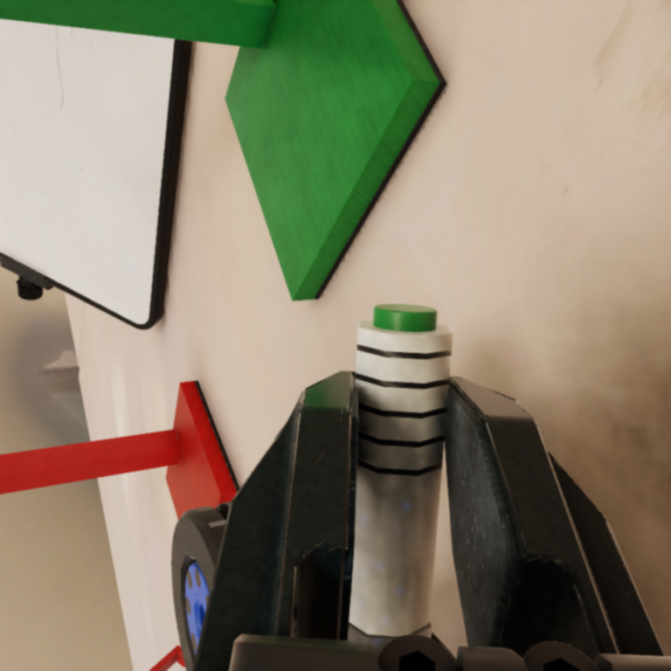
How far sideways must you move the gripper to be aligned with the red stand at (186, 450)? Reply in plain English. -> Probably 3.8 inches left.
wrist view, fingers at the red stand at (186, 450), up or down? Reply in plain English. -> I'd say down.
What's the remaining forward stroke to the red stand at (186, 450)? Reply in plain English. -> 6.8 inches more.
